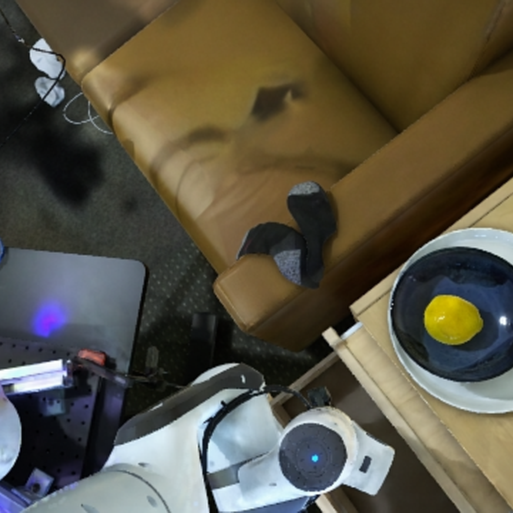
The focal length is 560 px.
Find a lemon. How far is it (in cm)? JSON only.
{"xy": [446, 318], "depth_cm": 76.0}
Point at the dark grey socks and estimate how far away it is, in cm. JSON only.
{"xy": [307, 195], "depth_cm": 93.4}
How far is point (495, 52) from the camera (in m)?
0.929
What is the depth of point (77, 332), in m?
0.939
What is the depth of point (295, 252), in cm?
92.7
